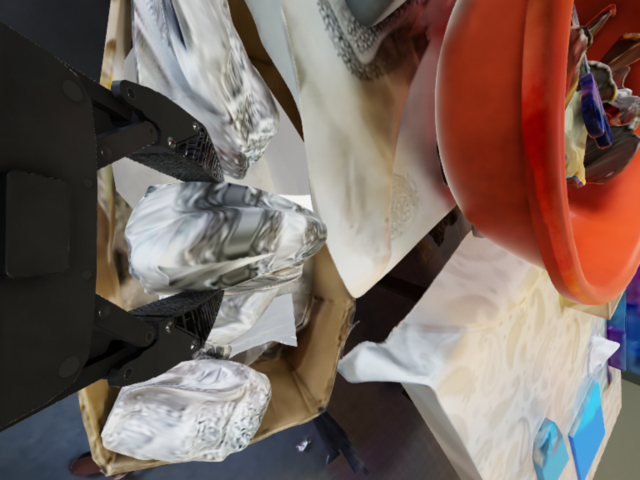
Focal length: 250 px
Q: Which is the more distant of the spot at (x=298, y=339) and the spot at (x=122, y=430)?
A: The spot at (x=298, y=339).
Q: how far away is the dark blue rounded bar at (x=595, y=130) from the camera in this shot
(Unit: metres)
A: 0.214 m.
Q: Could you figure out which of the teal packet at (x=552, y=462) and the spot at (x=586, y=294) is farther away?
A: The teal packet at (x=552, y=462).
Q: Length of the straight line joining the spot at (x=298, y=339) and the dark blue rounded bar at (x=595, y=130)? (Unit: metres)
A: 0.419 m.
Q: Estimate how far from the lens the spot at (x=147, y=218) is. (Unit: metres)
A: 0.148 m.
